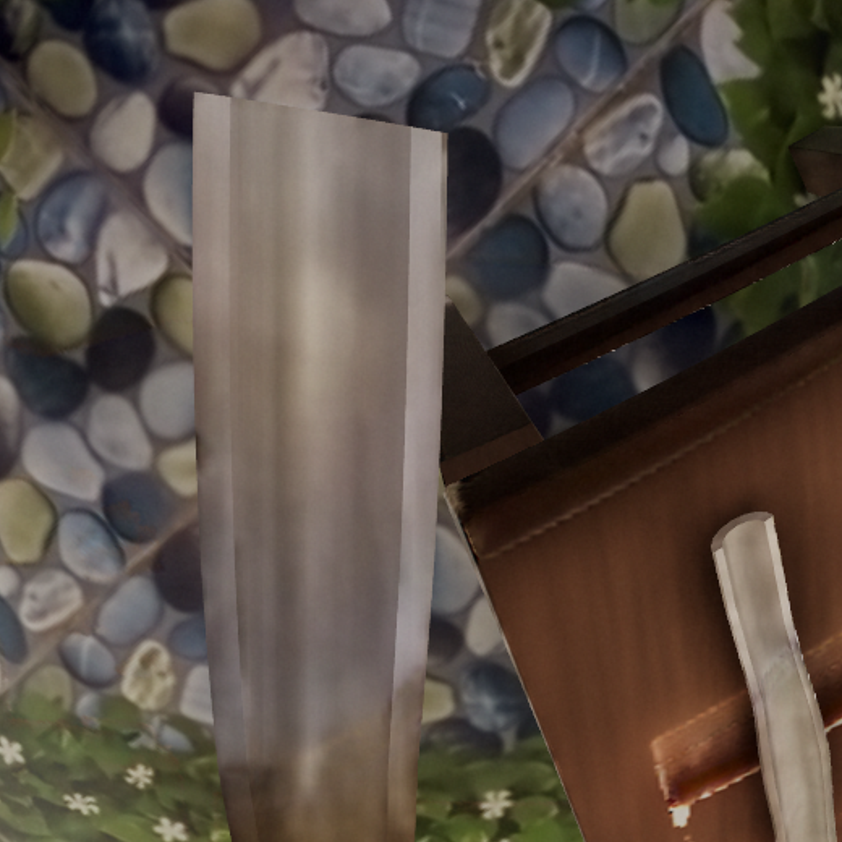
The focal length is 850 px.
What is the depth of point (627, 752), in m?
0.19
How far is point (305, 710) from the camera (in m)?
0.09
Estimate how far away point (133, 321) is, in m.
0.44
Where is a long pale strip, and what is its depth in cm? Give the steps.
Position in the image: (316, 624)
Opposite edges: (200, 561), (433, 561)
Span in the image = 433 - 200 = 233 px
True span ~ 2.3 cm
Depth = focal length * true span / span in the image = 850 * 2.3 / 233 = 8.4 cm
